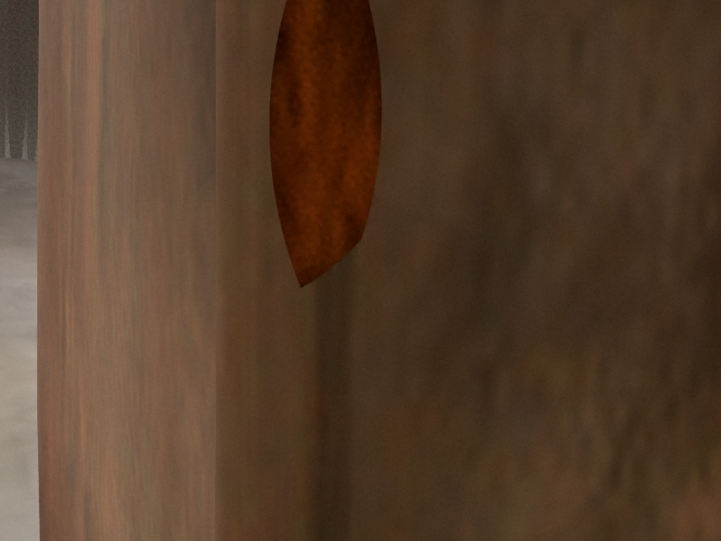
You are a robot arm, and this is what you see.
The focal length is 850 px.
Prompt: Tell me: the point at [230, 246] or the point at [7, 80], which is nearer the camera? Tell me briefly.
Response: The point at [230, 246] is nearer the lens.

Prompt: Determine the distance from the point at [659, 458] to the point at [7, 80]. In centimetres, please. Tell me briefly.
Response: ~176.5 centimeters

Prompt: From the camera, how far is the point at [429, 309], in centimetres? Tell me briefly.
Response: Roughly 1.9 centimeters from the viewpoint.

